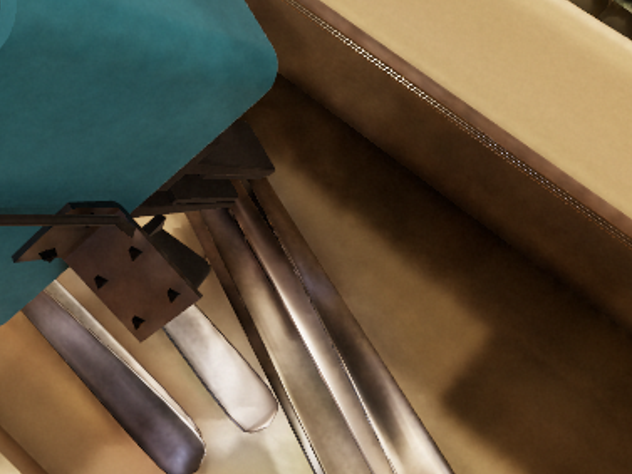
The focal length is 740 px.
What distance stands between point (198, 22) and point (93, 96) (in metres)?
0.03

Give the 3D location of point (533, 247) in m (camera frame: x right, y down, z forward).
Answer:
(0.091, 0.004, 0.318)

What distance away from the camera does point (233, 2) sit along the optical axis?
7.26 inches

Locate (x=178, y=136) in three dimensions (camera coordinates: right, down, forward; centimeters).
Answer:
(-3.5, -2.5, 18.5)

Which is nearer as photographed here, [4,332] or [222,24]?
[222,24]

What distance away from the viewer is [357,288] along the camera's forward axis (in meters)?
0.32

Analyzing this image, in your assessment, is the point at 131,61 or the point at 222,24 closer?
the point at 131,61

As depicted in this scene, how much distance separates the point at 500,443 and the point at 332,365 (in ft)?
0.24

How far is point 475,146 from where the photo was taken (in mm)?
292

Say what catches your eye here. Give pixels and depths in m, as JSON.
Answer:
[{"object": "metal utensil", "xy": [384, 409], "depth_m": 0.281}]

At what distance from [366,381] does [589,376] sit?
9.6cm

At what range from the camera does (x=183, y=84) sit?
162 mm

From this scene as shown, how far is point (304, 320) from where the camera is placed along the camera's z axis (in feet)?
0.96

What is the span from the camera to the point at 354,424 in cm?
27.9

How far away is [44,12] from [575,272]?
249mm

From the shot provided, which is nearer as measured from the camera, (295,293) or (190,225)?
(295,293)

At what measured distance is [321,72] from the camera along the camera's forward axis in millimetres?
327

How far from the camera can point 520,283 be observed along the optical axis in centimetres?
32.3
